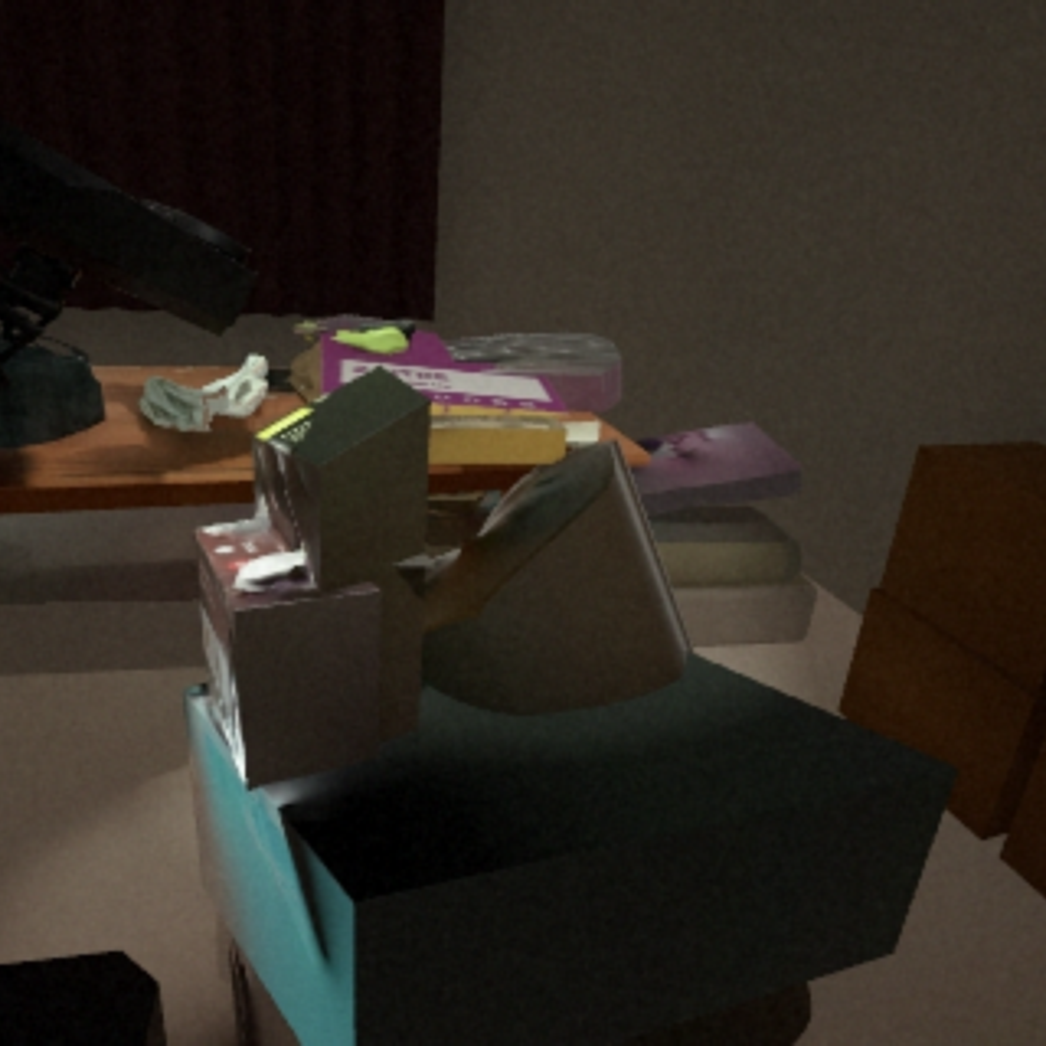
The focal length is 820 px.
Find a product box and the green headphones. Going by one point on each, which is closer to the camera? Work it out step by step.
Product box: pixel (266, 635), depth ≈ 81.2 cm
Green headphones: pixel (390, 335), depth ≈ 139.6 cm
Depths: 81.2 < 139.6
Answer: product box
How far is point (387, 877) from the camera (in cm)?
78.5
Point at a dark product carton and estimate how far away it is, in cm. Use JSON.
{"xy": [357, 452], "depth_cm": 79.6}
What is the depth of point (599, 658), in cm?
106.0
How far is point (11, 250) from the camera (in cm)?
257.4
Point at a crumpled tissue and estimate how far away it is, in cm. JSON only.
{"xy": [158, 397], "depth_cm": 122.3}
